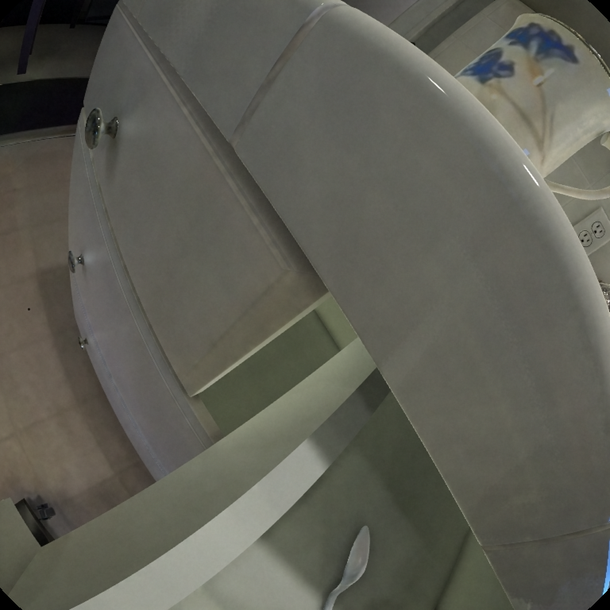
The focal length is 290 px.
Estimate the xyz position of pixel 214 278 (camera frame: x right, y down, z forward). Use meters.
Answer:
(-0.036, -0.011, 0.111)

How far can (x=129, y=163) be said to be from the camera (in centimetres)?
14.0

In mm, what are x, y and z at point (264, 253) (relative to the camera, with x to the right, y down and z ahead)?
(-13, -16, 90)

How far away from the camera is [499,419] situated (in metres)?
0.049

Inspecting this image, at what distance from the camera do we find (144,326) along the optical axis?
0.188 m

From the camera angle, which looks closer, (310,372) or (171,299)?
(171,299)

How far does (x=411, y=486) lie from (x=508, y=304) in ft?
0.843

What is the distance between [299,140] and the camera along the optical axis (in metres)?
0.060

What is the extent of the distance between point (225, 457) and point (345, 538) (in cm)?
13.3

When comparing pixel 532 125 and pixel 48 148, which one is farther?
pixel 48 148

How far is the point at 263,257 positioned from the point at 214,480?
0.077 meters

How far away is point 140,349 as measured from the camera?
0.203m

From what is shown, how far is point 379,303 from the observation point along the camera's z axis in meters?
0.061

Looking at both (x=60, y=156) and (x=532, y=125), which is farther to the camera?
(x=60, y=156)

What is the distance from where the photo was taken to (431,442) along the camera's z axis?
6.2cm

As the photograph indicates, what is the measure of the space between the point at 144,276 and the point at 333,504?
20.2 centimetres

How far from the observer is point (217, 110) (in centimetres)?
7.4

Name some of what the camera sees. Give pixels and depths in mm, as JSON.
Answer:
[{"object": "spoon", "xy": [361, 558], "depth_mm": 140}]
